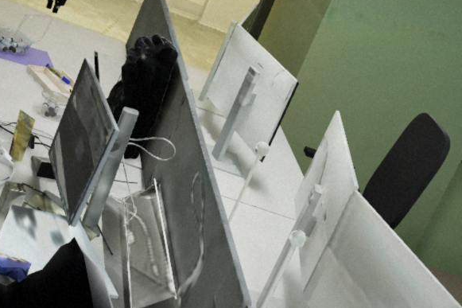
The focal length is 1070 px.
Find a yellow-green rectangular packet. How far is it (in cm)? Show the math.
Position in the image: (16, 154)
Edges: (15, 159), (27, 114)
Span in the image = √((27 - 15)² + (159 - 114)²) = 47 px
Physical span ≈ 17.0 cm
Depth = focal length · physical span / span in the image = 1070 · 17.0 / 47 = 387.0 cm
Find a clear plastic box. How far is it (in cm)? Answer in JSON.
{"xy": [27, 36], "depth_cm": 464.5}
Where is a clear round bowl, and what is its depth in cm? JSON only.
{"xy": [53, 110], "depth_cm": 416.8}
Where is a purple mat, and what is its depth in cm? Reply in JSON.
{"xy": [44, 59], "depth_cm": 479.8}
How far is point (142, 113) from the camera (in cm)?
408.3
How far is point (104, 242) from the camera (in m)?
3.427
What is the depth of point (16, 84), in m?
4.380
